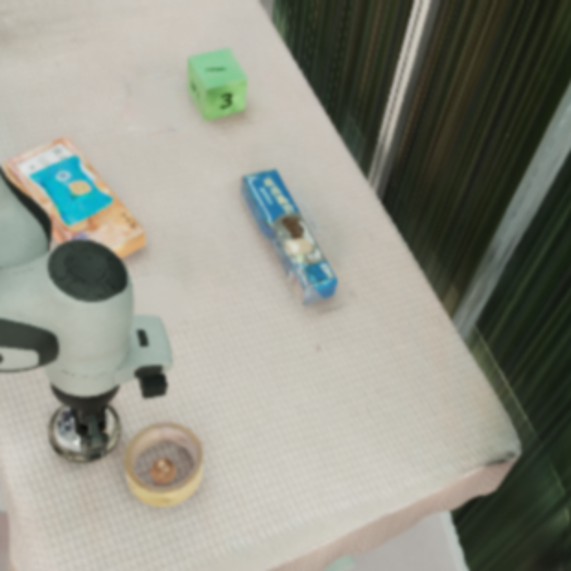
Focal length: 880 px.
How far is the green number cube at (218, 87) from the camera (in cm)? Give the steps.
Real size ≈ 9.8 cm
Endpoints: (209, 51), (225, 115)
Apparent size = √((225 − 209)² + (115 − 51)²) = 66 px
Distance from the camera = focal length × real size ÷ apparent size = 880 × 9.8 ÷ 66 = 130.7 cm
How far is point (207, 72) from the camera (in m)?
1.35
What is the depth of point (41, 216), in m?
0.88
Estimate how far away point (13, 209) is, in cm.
85.0
